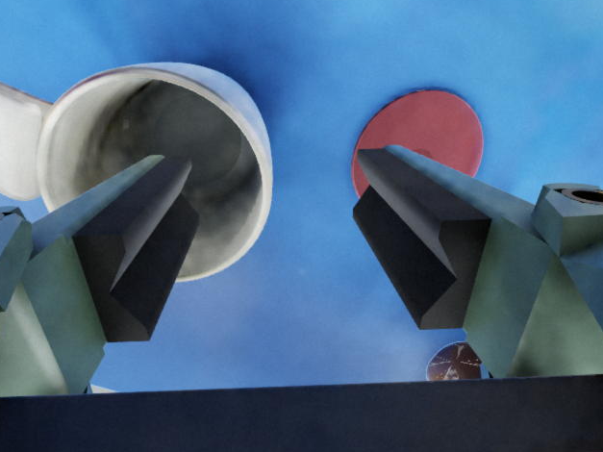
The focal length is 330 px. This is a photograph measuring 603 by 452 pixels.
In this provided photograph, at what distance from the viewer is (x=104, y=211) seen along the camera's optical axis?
54 millimetres

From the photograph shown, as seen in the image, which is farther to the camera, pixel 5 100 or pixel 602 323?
pixel 5 100

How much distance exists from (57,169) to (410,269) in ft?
0.370

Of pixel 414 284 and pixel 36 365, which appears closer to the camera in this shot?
pixel 36 365

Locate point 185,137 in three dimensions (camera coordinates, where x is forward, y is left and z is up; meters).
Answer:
(0.188, 0.071, 0.054)

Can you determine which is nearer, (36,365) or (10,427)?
(10,427)

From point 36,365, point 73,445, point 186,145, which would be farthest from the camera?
point 186,145

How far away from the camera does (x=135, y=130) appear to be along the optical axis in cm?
17.8

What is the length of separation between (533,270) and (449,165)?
0.205 meters

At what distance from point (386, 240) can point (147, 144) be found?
163mm

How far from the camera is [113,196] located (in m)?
0.059

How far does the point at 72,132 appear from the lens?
0.107 meters

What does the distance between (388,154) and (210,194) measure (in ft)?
0.462

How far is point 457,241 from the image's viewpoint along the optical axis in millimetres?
53

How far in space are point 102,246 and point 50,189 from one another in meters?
0.073

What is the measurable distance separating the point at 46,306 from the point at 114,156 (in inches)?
5.53

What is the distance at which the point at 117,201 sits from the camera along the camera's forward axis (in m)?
0.058

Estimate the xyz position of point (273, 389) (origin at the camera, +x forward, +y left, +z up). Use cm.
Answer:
(2.3, 0.2, -1.1)

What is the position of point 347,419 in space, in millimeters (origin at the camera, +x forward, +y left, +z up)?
(21, -3, -12)

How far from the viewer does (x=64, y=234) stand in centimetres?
4.5

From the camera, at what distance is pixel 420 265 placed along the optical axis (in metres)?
0.065

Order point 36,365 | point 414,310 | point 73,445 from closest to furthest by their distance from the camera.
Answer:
point 73,445
point 36,365
point 414,310

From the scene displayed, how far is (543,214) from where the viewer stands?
43 millimetres
